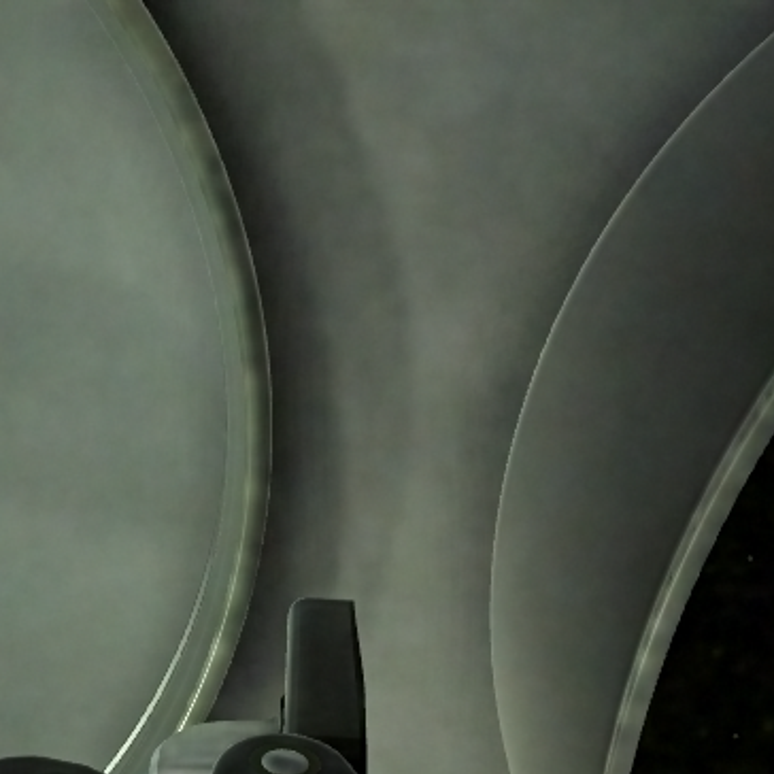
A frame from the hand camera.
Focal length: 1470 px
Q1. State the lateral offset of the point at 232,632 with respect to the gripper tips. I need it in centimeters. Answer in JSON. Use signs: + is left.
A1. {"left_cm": 4.2}

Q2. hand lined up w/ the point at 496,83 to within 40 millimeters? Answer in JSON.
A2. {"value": false}

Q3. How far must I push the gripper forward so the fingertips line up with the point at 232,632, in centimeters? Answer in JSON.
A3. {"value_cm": 6.0}

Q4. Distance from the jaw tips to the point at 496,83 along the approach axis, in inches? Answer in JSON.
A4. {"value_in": 3.0}

